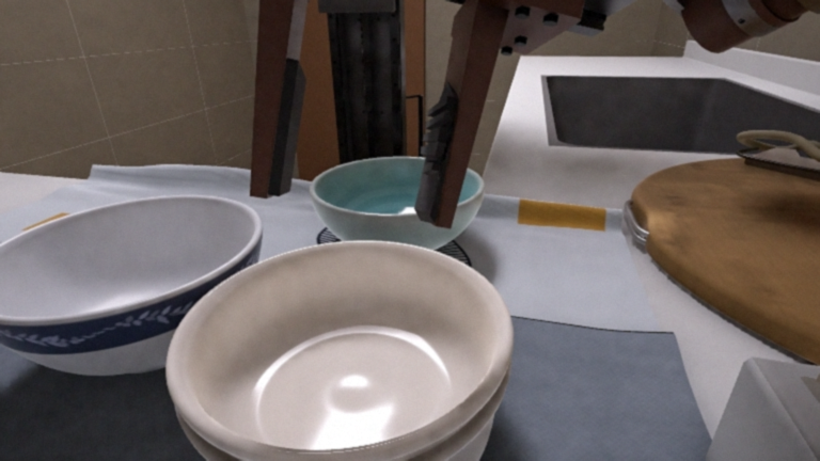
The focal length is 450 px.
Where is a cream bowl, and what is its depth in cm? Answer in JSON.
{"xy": [424, 350], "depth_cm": 19.9}
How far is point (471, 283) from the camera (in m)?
0.18
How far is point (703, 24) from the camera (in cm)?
33.2
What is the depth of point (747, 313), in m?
0.23
